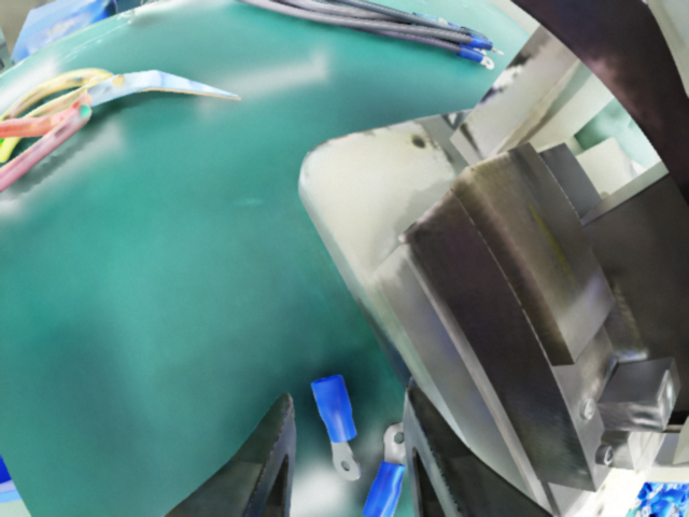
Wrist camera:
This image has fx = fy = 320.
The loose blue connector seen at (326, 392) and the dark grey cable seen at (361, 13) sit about 251 mm from each other.
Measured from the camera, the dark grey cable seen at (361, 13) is 191 mm away.
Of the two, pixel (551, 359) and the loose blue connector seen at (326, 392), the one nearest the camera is pixel (551, 359).
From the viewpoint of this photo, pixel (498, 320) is 76 mm away.
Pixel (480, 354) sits 88 mm from the camera.
